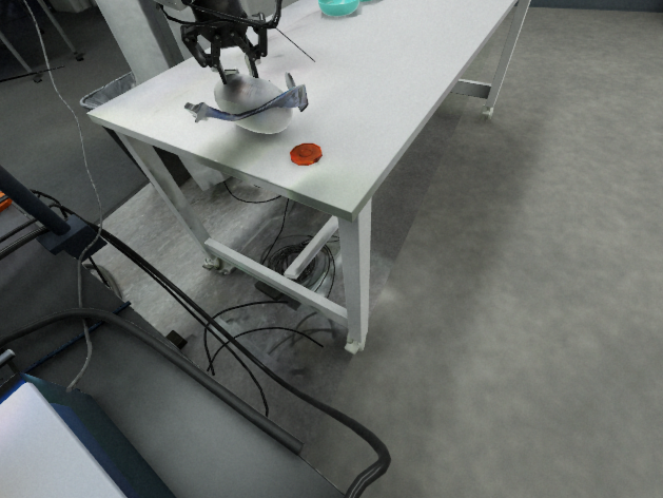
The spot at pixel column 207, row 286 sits 1317 millimeters from the camera.
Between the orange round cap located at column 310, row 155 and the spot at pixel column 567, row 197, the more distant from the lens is the spot at pixel column 567, row 197.
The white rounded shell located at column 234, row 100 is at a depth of 583 millimeters.
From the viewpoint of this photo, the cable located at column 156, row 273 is 679 millimeters away.
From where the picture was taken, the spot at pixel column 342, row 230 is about 590 millimeters away.
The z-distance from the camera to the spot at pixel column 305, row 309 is 1210 millimeters.
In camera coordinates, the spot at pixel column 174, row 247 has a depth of 1471 millimeters.
